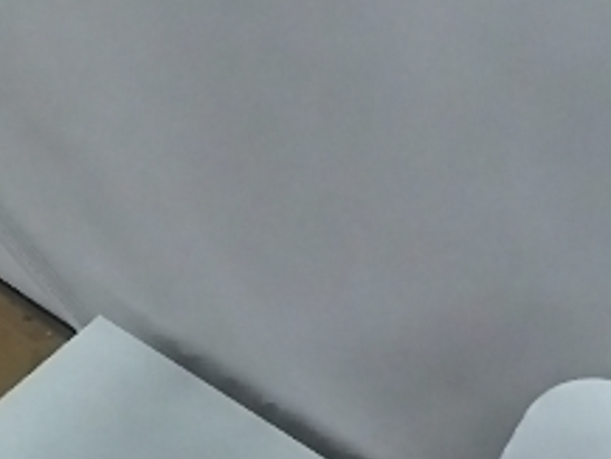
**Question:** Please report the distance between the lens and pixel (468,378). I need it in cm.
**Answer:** ~28.3 cm

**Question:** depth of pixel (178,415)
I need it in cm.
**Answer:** ~53.8 cm

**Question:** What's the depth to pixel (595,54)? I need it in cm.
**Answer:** ~14.0 cm

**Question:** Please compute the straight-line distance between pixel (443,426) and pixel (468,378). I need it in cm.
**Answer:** ~7.5 cm

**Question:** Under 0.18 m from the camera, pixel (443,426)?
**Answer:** no

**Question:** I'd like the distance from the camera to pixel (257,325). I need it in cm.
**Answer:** ~43.7 cm

